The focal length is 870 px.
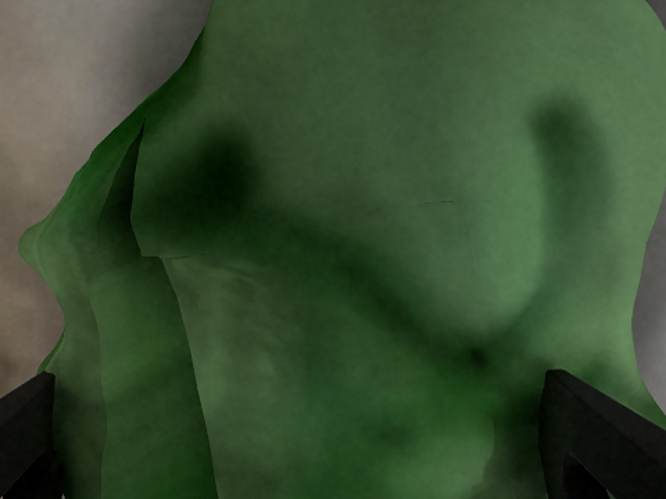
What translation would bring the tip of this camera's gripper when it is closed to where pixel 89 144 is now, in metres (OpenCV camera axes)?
(-0.046, -0.048, 0.030)

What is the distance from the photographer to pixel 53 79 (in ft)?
0.570

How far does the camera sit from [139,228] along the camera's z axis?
0.126 metres

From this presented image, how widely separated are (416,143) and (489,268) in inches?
0.92

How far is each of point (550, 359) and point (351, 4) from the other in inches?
2.73

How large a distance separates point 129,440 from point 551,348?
7.1cm

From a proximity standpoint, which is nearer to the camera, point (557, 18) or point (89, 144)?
point (557, 18)

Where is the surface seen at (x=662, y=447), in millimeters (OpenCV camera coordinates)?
(42, 25, 112)

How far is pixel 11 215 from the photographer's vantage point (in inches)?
7.25

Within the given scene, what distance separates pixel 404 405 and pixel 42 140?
9.7cm

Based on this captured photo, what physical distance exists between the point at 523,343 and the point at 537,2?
5.4 cm

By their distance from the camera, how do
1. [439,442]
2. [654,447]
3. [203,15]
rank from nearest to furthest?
[654,447]
[439,442]
[203,15]

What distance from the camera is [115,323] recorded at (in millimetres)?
134

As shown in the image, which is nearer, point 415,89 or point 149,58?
point 415,89

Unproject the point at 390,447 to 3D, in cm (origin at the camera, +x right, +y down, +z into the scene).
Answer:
(0.9, 3.0, 13.3)

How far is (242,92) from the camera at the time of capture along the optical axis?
0.124 meters

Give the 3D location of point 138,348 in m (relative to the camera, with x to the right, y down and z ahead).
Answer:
(-0.031, 0.016, 0.137)

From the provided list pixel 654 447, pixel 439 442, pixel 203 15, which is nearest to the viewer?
pixel 654 447

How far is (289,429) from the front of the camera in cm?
12.5

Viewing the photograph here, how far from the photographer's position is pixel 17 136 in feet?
0.583

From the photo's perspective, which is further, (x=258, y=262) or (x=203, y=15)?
(x=203, y=15)

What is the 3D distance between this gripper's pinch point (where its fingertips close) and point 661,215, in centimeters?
9.2

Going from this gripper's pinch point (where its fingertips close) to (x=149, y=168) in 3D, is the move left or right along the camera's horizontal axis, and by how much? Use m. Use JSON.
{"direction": "left", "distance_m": 0.023}

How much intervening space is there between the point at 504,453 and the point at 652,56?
6.8cm

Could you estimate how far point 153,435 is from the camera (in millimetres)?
140

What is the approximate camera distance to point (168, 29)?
17.1cm

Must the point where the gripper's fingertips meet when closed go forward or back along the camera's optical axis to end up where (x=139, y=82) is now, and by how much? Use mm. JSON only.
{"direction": "forward", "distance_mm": 25}
